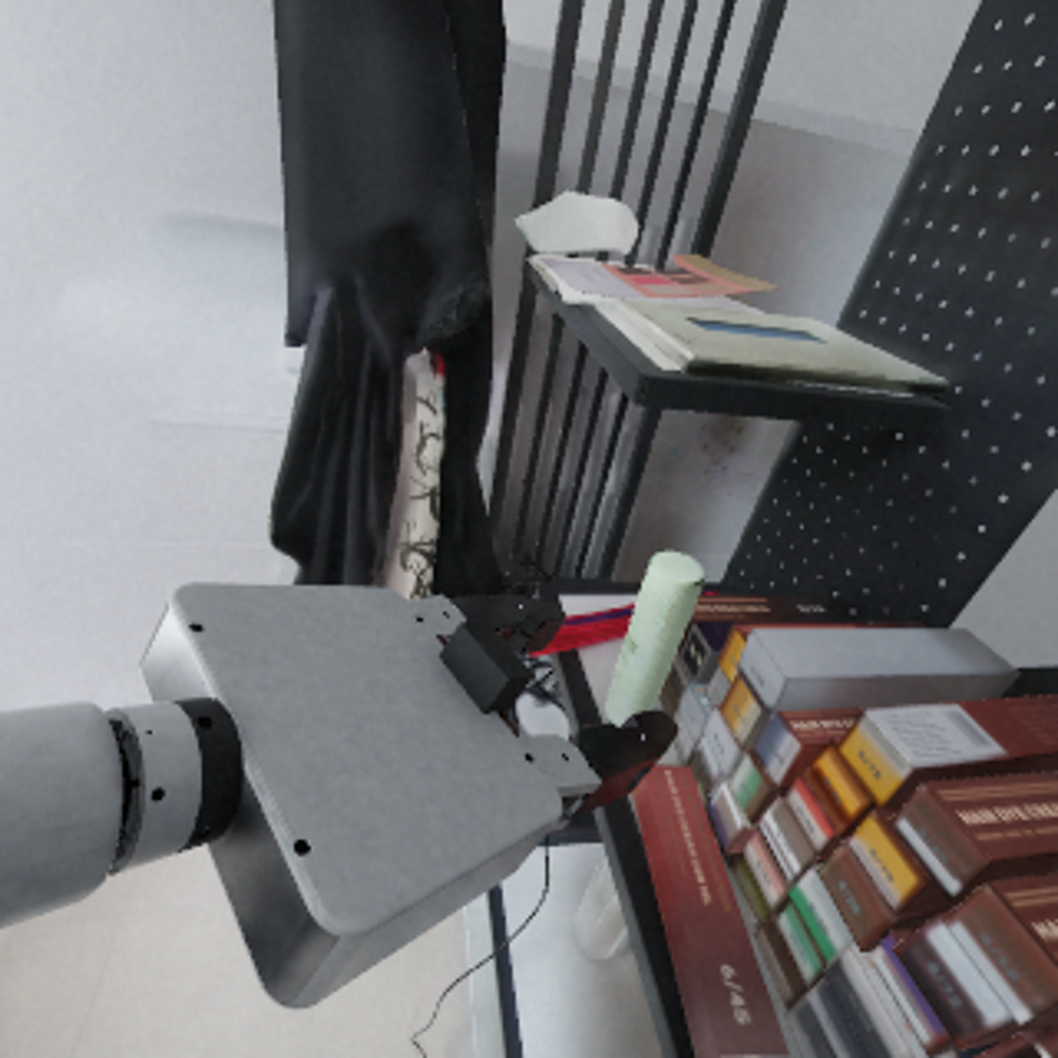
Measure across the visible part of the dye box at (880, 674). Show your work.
Real size ≈ 20.1 cm
Edge pixels: (741, 674), (1018, 674)
Size in pixels = 1018 - 741 = 277 px
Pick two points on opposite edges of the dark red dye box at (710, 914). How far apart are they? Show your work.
Real size ≈ 5.2 cm
Edge pixels: (665, 929), (736, 906)
Size in pixels = sqrt((736 - 665)^2 + (929 - 906)^2) = 75 px
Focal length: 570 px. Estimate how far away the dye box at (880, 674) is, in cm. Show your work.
Distance from the camera = focal length * real size / size in pixels = 570 * 20.1 / 277 = 41.4 cm
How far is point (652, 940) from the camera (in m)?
0.400
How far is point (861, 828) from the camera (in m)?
0.323
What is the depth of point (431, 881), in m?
0.181
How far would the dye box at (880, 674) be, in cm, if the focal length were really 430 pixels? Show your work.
Distance from the camera = focal length * real size / size in pixels = 430 * 20.1 / 277 = 31.2 cm
